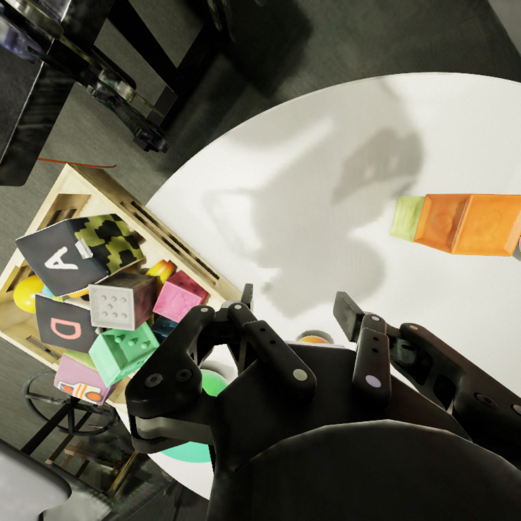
Q: Please report the up or down distance, in the wrist camera image, between the gripper's pointing line and the orange cube at pixel (x=488, y=233). (in mm)
A: Moving 48mm up aligns it.
Q: left or right of the jaws: the light green cube at pixel (x=409, y=221)
A: For the light green cube at pixel (x=409, y=221), it's right.
Q: What two moves in the plane normal to the approach direction would put the TCP in line with the spot at (x=252, y=133)? (in mm)
A: 41mm to the left and 160mm up in the end effector's frame.
Q: How far forward of the tool tip is the spot at (x=409, y=106), along the tool axis? (in mm)
A: I'd say 129mm.
Q: What distance is the grey block at pixel (x=131, y=292) from the robot's fingertips? (in mm)
A: The grey block at pixel (x=131, y=292) is 190mm away.
Q: if the hand moves 60mm straight ahead, does it still fall short of the orange cube at pixel (x=488, y=233)
Answer yes or no.
A: no
Q: How far is the light green cube at pixel (x=409, y=221) from me, looking through this camera? (in mm)
A: Roughly 248mm from the viewpoint.
